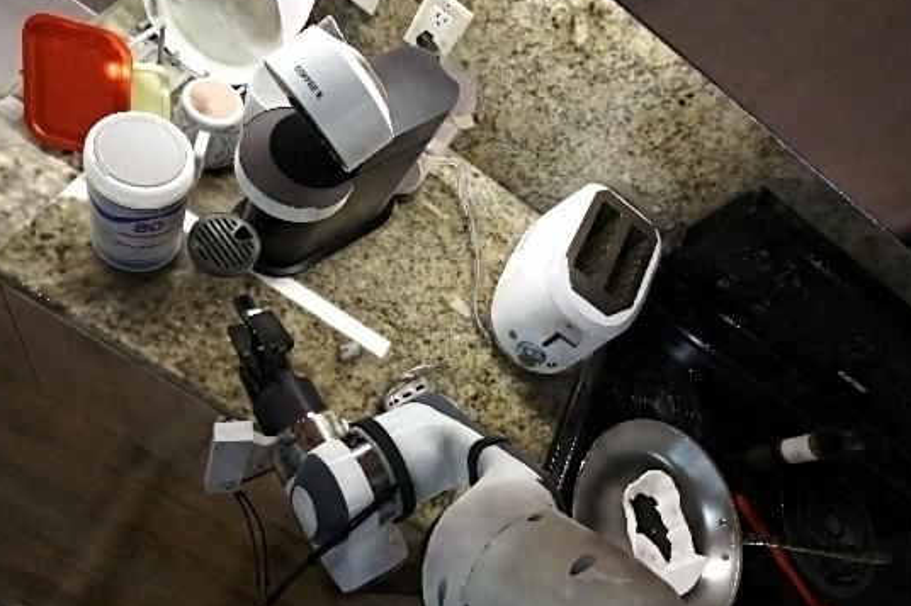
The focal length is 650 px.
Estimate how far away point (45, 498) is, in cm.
143.7
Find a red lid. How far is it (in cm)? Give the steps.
Location: (58, 97)
Edges: (77, 20), (77, 152)
Span in the image = 152 - 20 = 132 px
Physical span: about 16.3 cm
Distance = focal length * physical span / span in the image = 650 * 16.3 / 132 = 80.3 cm
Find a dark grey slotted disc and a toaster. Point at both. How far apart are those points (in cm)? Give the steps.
Dark grey slotted disc: at (223, 248), depth: about 84.9 cm
Toaster: at (575, 292), depth: about 92.6 cm
Offset in the image plane: about 47.7 cm
Depth offset = 92.6 - 84.9 = 7.7 cm
Straight-line distance = sqrt(offset in the image plane^2 + depth offset^2) = sqrt(47.7^2 + 7.7^2) = 48.3 cm
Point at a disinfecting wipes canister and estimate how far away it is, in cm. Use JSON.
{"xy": [138, 233], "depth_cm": 75.6}
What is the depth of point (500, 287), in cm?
105.3
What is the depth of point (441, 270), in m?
1.07
